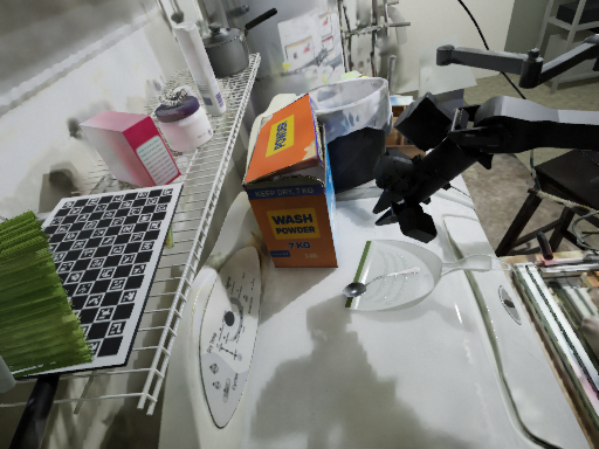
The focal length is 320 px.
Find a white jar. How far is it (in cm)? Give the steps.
Location: (193, 136)
Edges: (166, 139), (209, 123)
Apparent size = √((209 - 166)² + (139 - 123)²) = 46 px
Actual size ≈ 10.0 cm
Distance = focal length · actual size / apparent size = 320 · 10.0 / 46 = 69.6 cm
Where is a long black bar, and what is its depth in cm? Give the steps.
Location: (26, 429)
Edges: (24, 407), (48, 417)
Apparent size = √((48 - 24)² + (417 - 407)²) = 26 px
Actual size ≈ 2.2 cm
Distance = focal length · actual size / apparent size = 320 · 2.2 / 26 = 27.1 cm
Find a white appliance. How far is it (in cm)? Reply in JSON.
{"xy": [552, 423], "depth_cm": 52.7}
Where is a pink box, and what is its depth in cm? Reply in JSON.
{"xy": [140, 145], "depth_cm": 56.6}
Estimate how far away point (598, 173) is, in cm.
116.2
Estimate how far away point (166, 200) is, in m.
0.498
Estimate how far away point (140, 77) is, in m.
1.024
